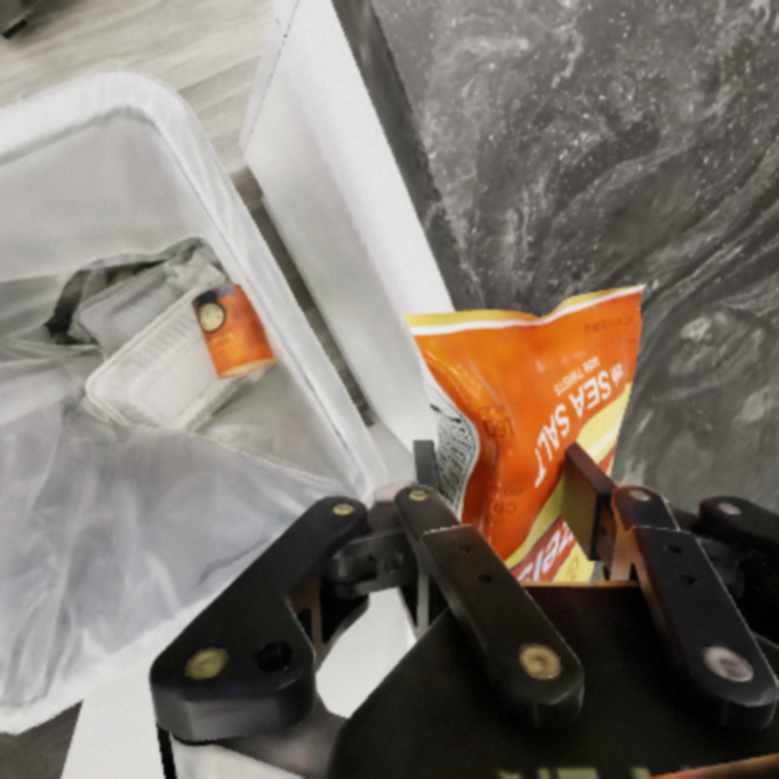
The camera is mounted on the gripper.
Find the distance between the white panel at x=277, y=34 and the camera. 37.4 cm
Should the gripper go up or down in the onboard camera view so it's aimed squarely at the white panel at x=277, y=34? up
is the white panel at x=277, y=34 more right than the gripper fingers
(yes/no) no
